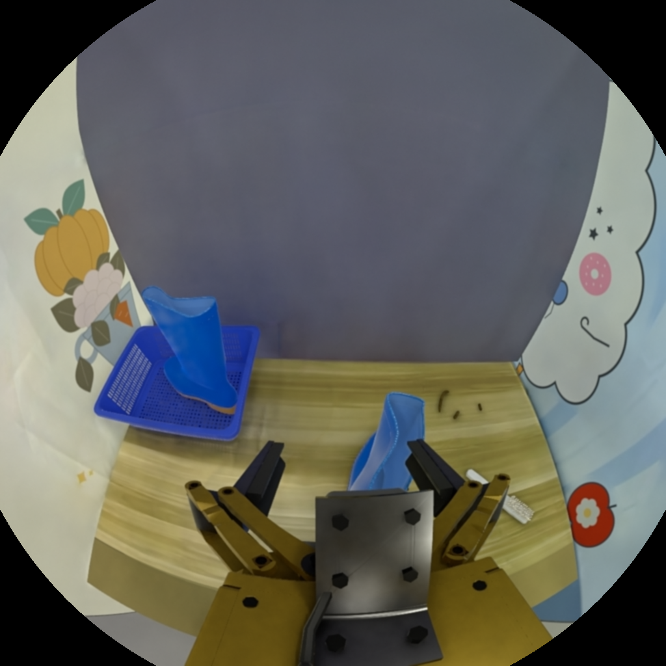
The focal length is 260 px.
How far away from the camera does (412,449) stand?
0.160 meters

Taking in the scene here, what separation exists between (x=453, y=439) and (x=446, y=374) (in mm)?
181

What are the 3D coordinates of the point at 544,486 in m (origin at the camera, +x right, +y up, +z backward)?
(0.464, -0.336, -0.363)

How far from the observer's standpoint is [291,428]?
0.488m

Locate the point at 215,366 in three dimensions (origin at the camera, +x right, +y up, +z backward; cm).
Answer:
(-19.0, -5.4, -39.0)

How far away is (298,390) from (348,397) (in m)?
0.110

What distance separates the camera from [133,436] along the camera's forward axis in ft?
1.398

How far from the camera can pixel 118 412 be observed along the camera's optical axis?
415mm

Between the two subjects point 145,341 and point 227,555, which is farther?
point 145,341

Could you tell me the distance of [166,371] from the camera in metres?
0.518

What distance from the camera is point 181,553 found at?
0.276 metres

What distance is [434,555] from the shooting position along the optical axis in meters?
0.063

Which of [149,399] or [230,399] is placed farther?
[149,399]

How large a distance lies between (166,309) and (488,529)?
1.397ft

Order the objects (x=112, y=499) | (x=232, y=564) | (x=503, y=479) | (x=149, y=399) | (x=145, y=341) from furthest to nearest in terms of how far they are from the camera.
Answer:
(x=145, y=341) → (x=149, y=399) → (x=112, y=499) → (x=503, y=479) → (x=232, y=564)

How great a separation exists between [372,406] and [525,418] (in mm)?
397

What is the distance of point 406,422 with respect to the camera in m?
0.263
